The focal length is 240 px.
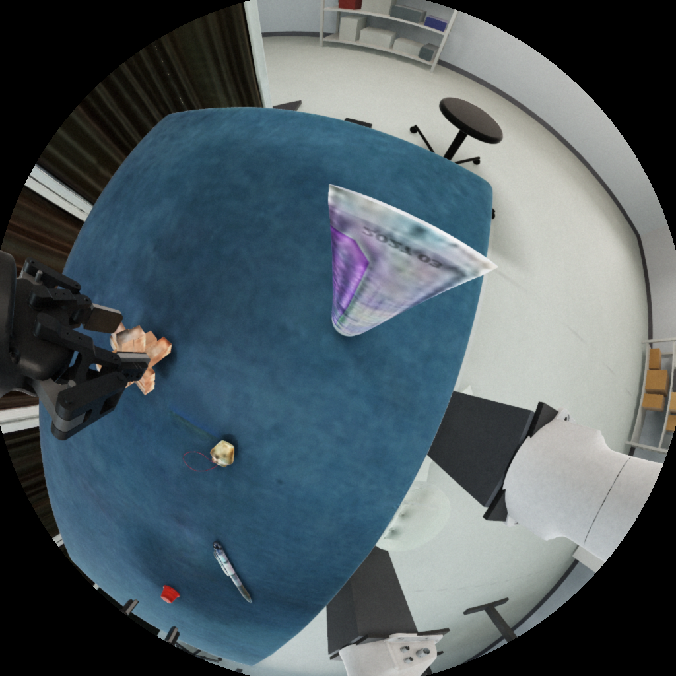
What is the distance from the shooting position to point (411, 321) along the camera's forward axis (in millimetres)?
224

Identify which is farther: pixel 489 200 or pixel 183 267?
pixel 489 200

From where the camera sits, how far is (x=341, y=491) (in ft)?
0.685

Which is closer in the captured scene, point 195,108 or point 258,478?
point 258,478

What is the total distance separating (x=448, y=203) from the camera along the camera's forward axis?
0.238 metres

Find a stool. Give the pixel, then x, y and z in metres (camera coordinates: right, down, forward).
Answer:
(460, 112), at (0.512, -0.943, 0.593)

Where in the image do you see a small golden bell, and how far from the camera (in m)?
(223, 448), 0.189 m

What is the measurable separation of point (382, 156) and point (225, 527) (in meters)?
0.486

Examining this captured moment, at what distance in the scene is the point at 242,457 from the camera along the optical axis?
0.205 metres

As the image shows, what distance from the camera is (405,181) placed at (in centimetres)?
23.6

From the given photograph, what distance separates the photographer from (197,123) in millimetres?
230

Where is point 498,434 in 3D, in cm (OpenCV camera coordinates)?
(22.7, 13.6, 26.8)

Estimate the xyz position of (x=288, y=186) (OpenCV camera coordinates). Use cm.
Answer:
(-5.5, -16.9, 22.7)

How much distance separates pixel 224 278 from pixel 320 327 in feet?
0.356

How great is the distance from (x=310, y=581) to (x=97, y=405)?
1.038 feet

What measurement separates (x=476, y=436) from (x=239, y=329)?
0.363m

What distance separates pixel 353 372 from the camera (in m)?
0.218

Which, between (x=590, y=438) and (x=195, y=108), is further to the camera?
(x=195, y=108)

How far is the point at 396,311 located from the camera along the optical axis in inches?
4.23
